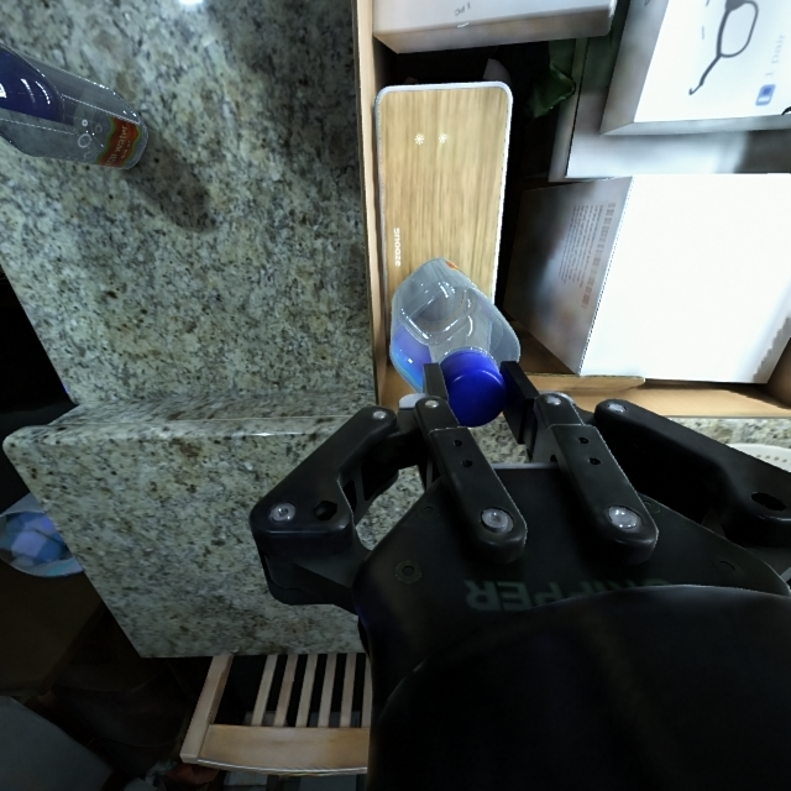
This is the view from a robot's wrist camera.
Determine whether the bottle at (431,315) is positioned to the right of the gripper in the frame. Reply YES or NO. NO
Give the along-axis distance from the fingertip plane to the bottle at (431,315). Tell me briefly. Around 2.8 centimetres forward.
